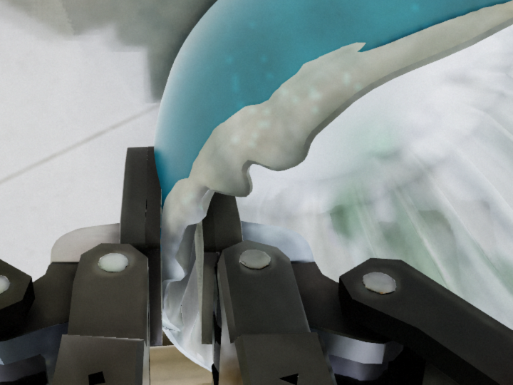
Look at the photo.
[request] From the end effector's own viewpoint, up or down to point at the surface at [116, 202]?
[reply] It has to go down to point at the surface at [116, 202].
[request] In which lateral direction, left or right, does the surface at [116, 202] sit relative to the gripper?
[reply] The answer is left.
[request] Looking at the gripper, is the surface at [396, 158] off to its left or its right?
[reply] My answer: right.
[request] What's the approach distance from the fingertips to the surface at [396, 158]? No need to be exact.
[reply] Around 4cm to go.
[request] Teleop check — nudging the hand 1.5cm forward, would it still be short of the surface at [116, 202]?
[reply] yes
